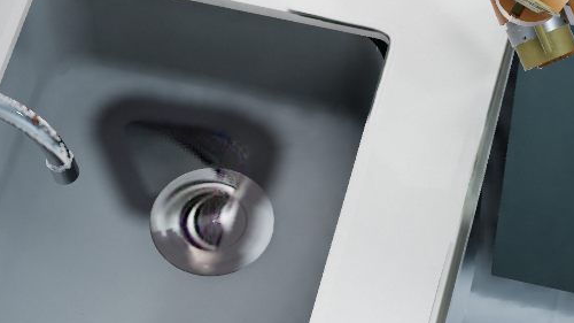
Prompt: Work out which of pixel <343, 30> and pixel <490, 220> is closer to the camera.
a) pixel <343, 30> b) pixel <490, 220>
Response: a

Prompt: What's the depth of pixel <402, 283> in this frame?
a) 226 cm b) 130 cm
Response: a

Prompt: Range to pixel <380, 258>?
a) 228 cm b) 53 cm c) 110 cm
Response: a

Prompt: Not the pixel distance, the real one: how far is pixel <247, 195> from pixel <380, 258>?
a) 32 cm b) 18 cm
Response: a

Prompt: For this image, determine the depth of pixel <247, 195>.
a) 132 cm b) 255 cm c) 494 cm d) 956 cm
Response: b

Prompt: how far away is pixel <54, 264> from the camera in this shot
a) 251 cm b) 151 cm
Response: a

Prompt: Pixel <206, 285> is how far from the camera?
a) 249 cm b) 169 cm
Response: a

